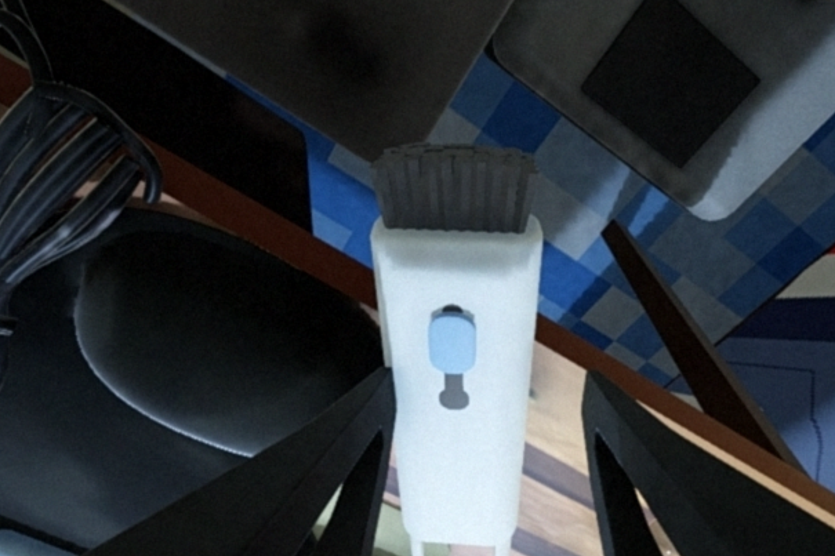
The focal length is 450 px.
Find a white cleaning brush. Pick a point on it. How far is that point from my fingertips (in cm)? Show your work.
Where the fingertips would meet: pixel (489, 388), depth ≈ 11.4 cm
White cleaning brush: pixel (438, 352), depth ≈ 10.2 cm
Ahead = object depth − fingertip depth = 10.2 − 11.4 = -1.2 cm
Right of the fingertips ≈ -1.2 cm
Down from the fingertips ≈ -1.1 cm
Straight-line distance = √(ahead² + right² + down²) = √((-1.2)² + (-1.2)² + (-1.1)²) = 2.0 cm
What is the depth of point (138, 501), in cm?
16.8
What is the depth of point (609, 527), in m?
0.091
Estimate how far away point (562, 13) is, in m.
0.581
